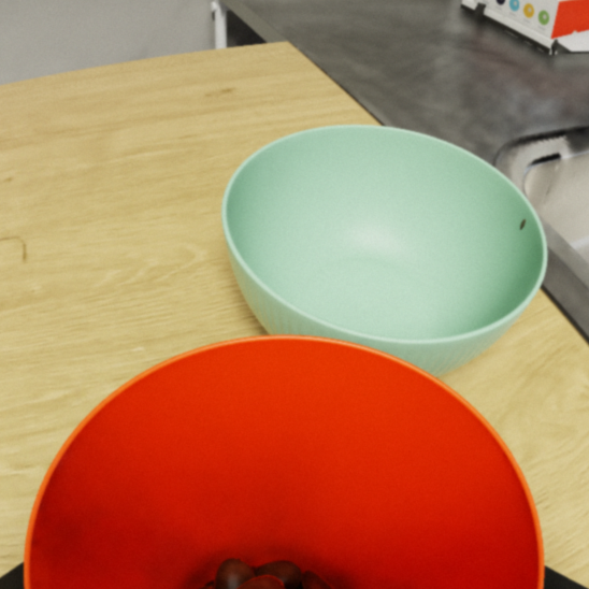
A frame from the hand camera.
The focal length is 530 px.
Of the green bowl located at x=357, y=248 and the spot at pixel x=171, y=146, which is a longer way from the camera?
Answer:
The spot at pixel x=171, y=146, by depth.
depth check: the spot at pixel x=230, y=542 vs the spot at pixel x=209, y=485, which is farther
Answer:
The spot at pixel x=230, y=542 is further away.
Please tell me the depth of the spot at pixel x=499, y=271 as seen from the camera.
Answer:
Around 25.2 cm.
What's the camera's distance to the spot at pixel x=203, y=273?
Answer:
About 29.0 cm from the camera.
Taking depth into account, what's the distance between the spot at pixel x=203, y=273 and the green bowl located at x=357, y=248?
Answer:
roughly 8.8 cm
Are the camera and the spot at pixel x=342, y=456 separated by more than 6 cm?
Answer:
Yes
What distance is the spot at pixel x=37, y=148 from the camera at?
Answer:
The depth is 36.6 cm.
